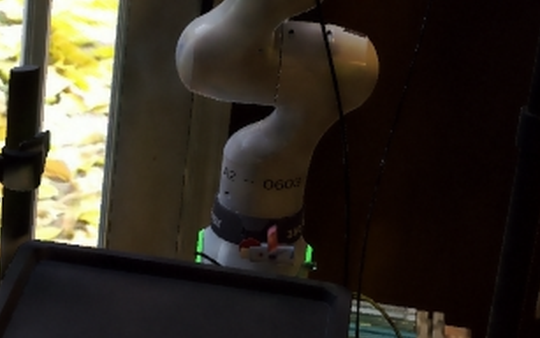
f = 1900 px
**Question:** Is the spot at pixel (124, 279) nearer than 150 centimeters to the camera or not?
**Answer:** No.

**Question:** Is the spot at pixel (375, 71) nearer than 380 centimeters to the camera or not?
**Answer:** Yes.

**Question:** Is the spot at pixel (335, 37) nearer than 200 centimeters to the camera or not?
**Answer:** No.

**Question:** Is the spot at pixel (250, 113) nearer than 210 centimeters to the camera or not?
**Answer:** No.

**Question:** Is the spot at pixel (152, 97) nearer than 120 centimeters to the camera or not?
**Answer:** No.

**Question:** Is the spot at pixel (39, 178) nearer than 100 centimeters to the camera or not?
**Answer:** No.

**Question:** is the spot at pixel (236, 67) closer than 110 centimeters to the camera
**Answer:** No.

